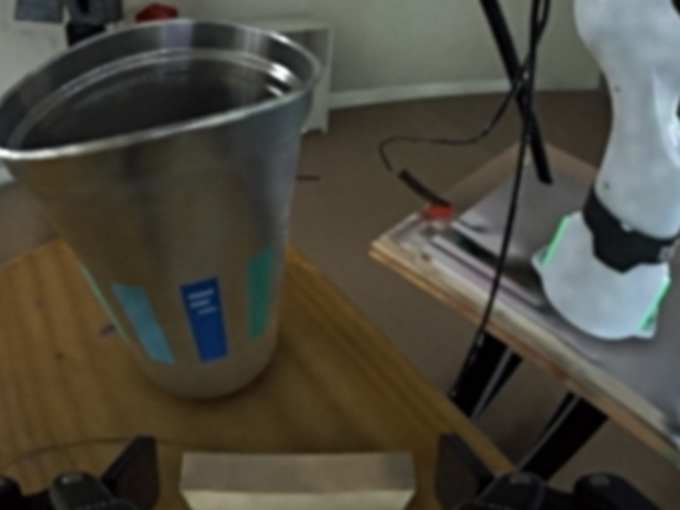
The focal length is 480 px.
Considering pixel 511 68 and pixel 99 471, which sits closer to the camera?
pixel 99 471

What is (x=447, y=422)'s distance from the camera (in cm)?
18.4

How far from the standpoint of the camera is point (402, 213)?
1973 millimetres

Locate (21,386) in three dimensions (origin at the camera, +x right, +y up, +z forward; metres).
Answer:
(-0.143, -0.057, 0.178)

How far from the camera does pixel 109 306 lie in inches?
5.66

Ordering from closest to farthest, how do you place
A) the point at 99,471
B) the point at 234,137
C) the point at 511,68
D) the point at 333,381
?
the point at 234,137, the point at 99,471, the point at 333,381, the point at 511,68

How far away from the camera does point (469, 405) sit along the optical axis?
3.367ft

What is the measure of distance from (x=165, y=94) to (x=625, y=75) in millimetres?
396

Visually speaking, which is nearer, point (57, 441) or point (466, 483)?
point (466, 483)

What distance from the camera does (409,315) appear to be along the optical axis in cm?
154.4

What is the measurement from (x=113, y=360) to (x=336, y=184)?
194.0cm

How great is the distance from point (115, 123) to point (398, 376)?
153 millimetres

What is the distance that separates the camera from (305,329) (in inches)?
8.47

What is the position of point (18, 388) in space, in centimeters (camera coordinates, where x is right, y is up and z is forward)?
(-14.4, -5.8, 17.7)

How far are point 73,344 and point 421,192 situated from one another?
549 mm

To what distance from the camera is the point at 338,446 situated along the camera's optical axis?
0.174m

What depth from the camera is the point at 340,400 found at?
7.45 inches
